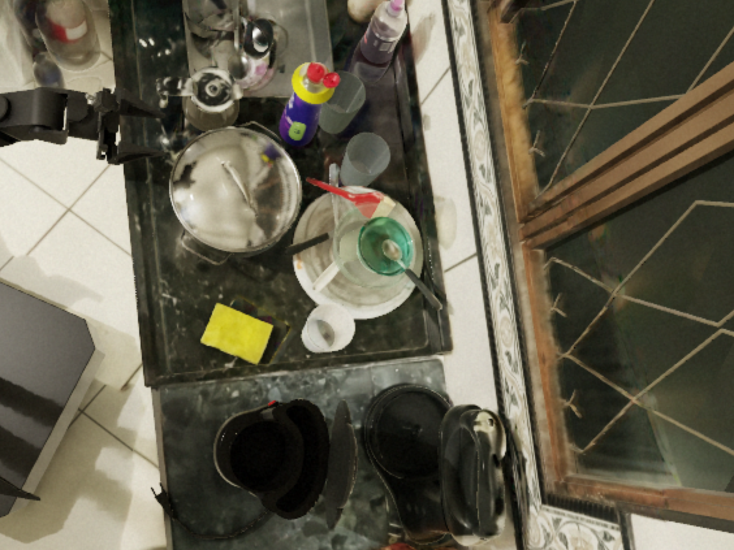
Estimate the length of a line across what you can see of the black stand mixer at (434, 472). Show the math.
Physical size ≈ 28.6 cm
Endpoints: (433, 541), (436, 392)
Apparent size = √((436 - 433)² + (541 - 392)²) = 149 px
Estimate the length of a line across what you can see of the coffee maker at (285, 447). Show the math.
Physical size ≈ 17.9 cm
Endpoints: (285, 402), (285, 518)
Apparent size = 518 - 402 = 116 px
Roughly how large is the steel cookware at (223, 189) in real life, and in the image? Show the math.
Physical size ≈ 23.2 cm
Endpoints: (169, 189), (300, 189)
Apparent size = 300 - 169 = 131 px
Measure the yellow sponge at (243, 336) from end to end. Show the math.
Physical size ≈ 11.5 cm
Endpoints: (209, 322), (266, 346)
Apparent size = √((266 - 209)² + (346 - 322)²) = 62 px
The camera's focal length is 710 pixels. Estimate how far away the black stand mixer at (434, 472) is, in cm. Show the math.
Depth = focal length · physical size / apparent size = 710 · 28.6 / 149 = 136.3 cm
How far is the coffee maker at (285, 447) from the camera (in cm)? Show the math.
Depth = focal length · physical size / apparent size = 710 · 17.9 / 116 = 109.6 cm
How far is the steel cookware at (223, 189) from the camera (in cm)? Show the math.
Depth = focal length · physical size / apparent size = 710 · 23.2 / 131 = 125.7 cm
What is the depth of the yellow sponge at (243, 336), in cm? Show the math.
Depth = focal length · physical size / apparent size = 710 · 11.5 / 62 = 131.7 cm
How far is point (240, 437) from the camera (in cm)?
113.4
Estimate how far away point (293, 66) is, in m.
1.63
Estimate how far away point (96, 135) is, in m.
1.14
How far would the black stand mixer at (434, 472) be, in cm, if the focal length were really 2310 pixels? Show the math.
Depth = focal length · physical size / apparent size = 2310 · 28.6 / 149 = 443.4 cm
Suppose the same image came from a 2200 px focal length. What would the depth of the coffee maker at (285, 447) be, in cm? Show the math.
Depth = focal length · physical size / apparent size = 2200 · 17.9 / 116 = 339.5 cm
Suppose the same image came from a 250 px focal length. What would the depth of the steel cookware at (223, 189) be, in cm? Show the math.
Depth = focal length · physical size / apparent size = 250 · 23.2 / 131 = 44.3 cm
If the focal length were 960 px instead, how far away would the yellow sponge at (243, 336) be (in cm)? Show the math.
Depth = focal length · physical size / apparent size = 960 · 11.5 / 62 = 178.1 cm
